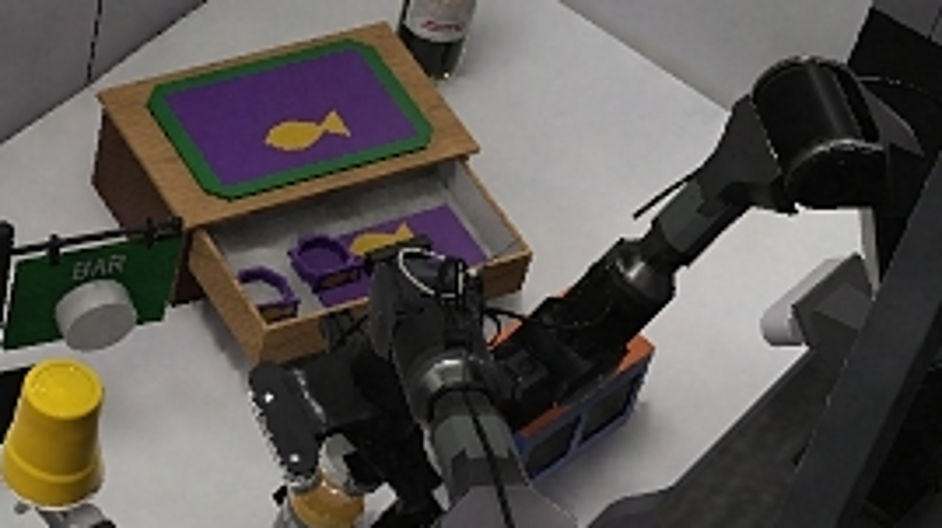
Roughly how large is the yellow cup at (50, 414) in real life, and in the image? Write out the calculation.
Actual size: about 10.2 cm
Edges: (50, 360), (50, 510)
Size in pixels = 510 - 360 = 150 px
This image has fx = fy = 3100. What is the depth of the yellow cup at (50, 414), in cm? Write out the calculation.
Distance = focal length * actual size / size in pixels = 3100 * 10.2 / 150 = 210.8 cm
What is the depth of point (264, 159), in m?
2.402
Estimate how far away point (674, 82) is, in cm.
272.8
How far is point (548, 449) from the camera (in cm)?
240.0
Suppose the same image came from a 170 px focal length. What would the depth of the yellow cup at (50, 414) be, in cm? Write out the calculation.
Distance = focal length * actual size / size in pixels = 170 * 10.2 / 150 = 11.6 cm
